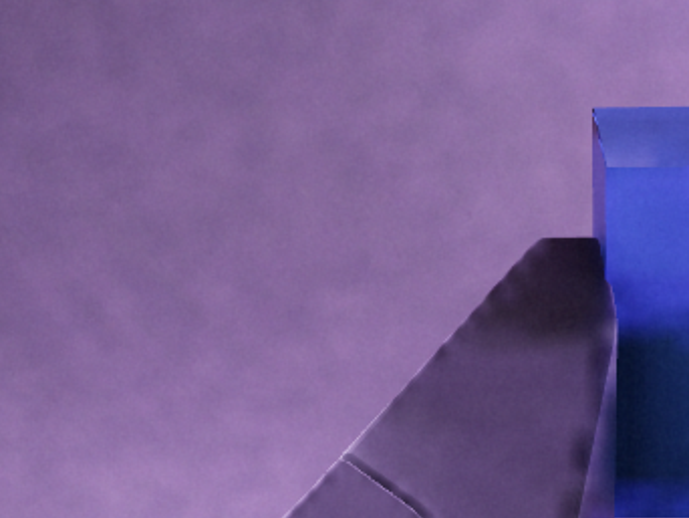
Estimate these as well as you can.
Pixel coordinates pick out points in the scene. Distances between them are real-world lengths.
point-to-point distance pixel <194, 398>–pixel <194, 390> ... 0.1 centimeters
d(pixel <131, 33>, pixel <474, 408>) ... 11.2 centimeters
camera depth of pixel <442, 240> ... 19.5 centimeters
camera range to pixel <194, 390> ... 20.3 centimeters
